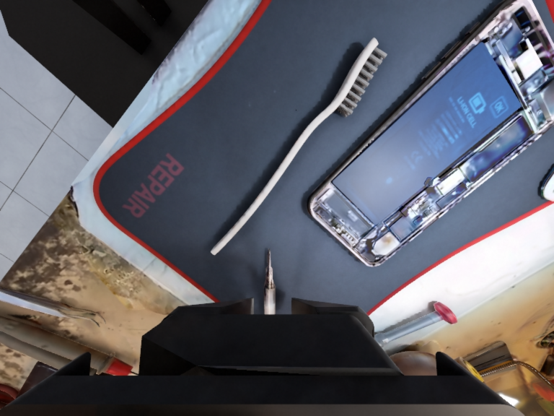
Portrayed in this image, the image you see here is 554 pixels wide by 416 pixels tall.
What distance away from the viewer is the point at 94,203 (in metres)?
0.121

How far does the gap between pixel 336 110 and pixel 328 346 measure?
11.5 cm

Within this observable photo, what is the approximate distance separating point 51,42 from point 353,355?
0.934 meters

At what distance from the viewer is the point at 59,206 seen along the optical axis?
0.121m

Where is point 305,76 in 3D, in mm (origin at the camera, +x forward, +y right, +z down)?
(98, 17, -77)

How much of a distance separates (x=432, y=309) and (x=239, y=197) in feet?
0.647

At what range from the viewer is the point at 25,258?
0.434 ft

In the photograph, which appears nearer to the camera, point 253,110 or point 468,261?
point 253,110

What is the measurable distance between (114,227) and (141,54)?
0.636 metres

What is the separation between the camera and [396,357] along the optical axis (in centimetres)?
15.1

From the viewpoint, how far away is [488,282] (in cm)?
14.3

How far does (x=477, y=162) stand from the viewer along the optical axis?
0.353 feet

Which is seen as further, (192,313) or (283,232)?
(283,232)

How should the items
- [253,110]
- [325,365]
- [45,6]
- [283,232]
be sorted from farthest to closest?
1. [45,6]
2. [283,232]
3. [253,110]
4. [325,365]

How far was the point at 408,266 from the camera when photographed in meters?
0.134

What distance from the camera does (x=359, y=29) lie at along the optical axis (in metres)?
0.092

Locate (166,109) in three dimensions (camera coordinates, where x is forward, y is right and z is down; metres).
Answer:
(0.105, -0.070, -0.062)
